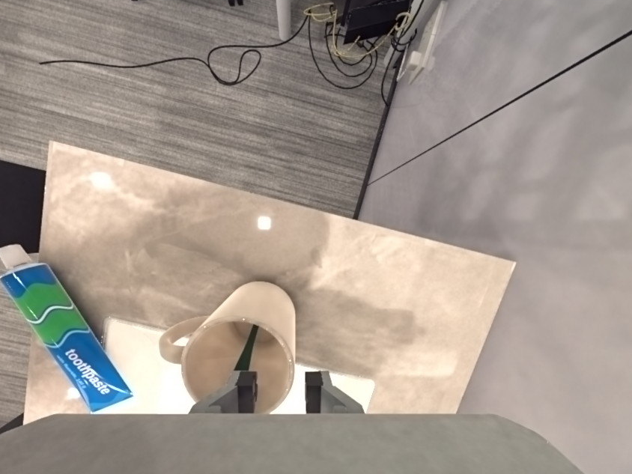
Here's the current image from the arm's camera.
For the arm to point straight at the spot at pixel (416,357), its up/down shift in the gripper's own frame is 2.0 inches down.
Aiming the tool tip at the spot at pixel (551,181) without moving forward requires 10.5 inches to the right and 5.5 inches up.
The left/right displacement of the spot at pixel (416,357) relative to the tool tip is 5.8 inches to the right.
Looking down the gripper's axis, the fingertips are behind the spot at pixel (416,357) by 4.9 inches.
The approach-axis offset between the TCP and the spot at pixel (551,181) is 4.8 inches.
